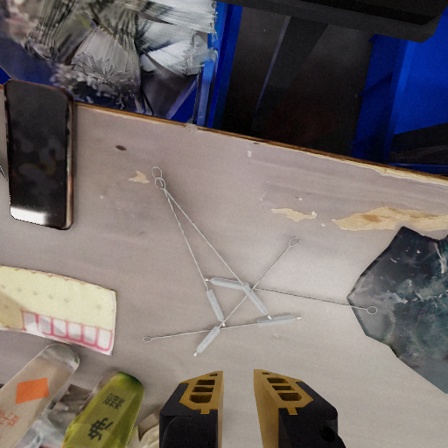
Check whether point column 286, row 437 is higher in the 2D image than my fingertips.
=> no
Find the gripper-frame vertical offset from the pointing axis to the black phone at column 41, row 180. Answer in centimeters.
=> 17 up
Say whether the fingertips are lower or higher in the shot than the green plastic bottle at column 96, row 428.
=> higher
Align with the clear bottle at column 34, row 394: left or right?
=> left
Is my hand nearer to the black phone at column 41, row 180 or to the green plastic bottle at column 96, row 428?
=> green plastic bottle
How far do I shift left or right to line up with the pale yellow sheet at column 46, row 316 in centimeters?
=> 28 left
